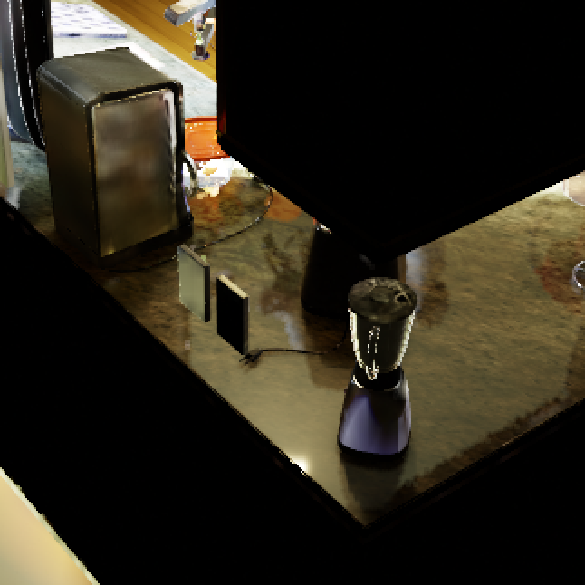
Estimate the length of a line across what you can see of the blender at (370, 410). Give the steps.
Actual span ≈ 11.1 cm
Edges: (342, 408), (410, 414)
Span in the image = √((410 - 342)² + (414 - 408)²) = 68 px
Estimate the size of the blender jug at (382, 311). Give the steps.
Actual span ≈ 14.8 cm
Edges: (382, 277), (382, 372)
Span in the image = 372 - 277 = 95 px
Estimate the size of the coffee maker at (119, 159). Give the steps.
Actual span ≈ 40.2 cm
Edges: (104, 49), (134, 257)
Span in the image = √((134 - 104)² + (257 - 49)²) = 210 px
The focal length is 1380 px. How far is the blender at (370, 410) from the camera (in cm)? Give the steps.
Depth = focal length × actual span / span in the image = 1380 × 11.1 / 68 = 225.3 cm
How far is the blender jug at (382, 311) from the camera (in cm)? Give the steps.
Depth = focal length × actual span / span in the image = 1380 × 14.8 / 95 = 215.0 cm
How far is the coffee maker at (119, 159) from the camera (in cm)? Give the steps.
Depth = focal length × actual span / span in the image = 1380 × 40.2 / 210 = 264.2 cm
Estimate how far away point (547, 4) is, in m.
1.789
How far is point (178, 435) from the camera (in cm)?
255.3
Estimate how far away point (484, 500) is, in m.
2.309
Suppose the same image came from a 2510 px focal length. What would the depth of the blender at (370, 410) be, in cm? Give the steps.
Depth = focal length × actual span / span in the image = 2510 × 11.1 / 68 = 409.7 cm
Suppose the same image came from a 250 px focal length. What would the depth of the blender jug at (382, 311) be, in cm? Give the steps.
Depth = focal length × actual span / span in the image = 250 × 14.8 / 95 = 38.9 cm
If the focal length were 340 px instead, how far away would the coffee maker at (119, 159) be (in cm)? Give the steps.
Depth = focal length × actual span / span in the image = 340 × 40.2 / 210 = 65.1 cm
